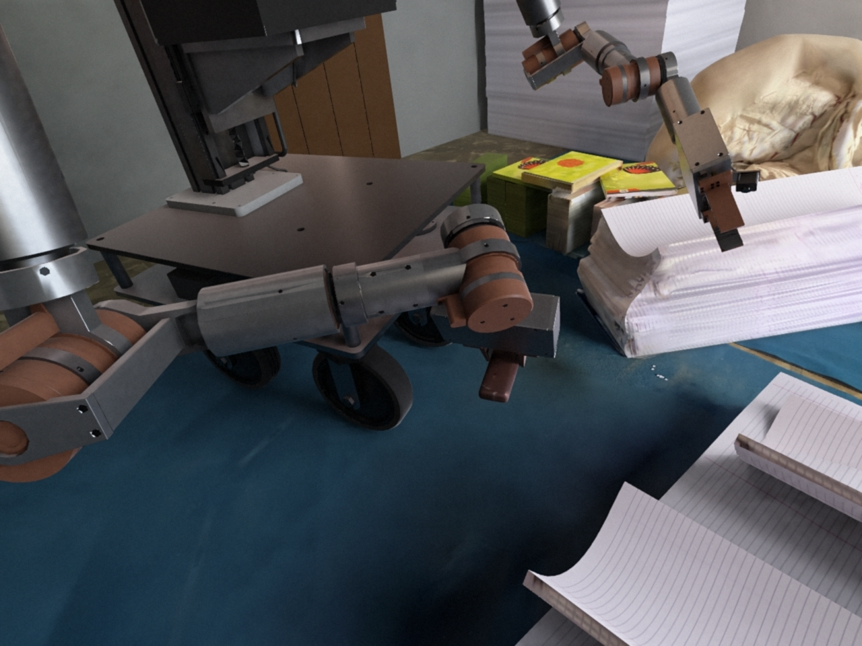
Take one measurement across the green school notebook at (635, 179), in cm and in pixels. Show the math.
Actual size ~ 17.3 cm
Edge pixels: (600, 183), (667, 177)
Size in pixels = sqrt((667 - 600)**2 + (183 - 177)**2) = 67 px
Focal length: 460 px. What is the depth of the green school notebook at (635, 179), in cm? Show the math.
Distance = focal length * actual size / size in pixels = 460 * 17.3 / 67 = 118.8 cm
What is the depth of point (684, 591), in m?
0.51
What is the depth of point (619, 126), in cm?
184.1
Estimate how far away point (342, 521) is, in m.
0.72
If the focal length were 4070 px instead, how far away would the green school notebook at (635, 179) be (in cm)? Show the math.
Distance = focal length * actual size / size in pixels = 4070 * 17.3 / 67 = 1050.9 cm
